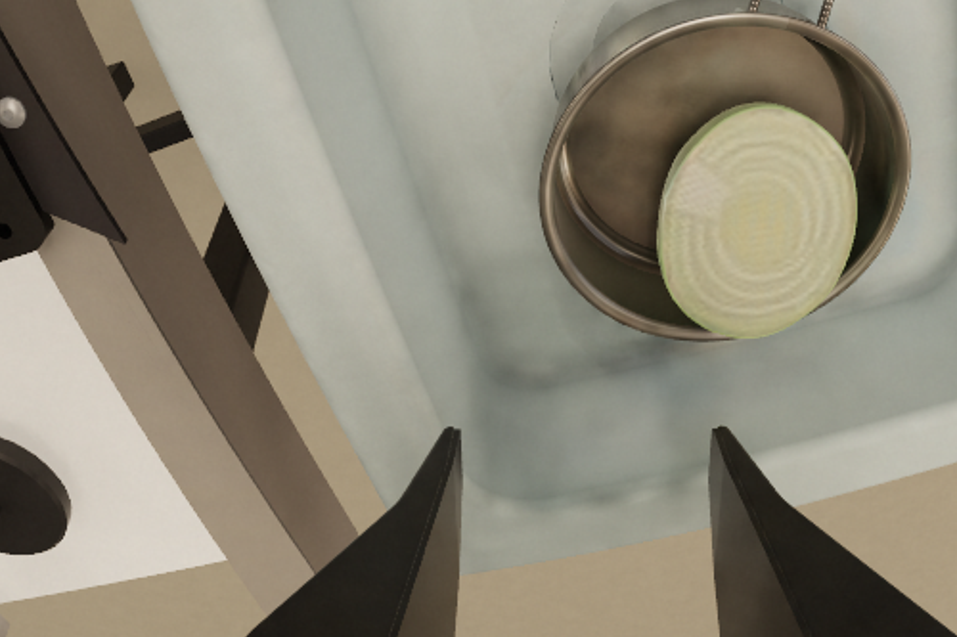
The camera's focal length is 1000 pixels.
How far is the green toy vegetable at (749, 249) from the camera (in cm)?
26.7
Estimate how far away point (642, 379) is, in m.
0.315
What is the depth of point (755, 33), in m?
0.261
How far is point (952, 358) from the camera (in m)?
0.286
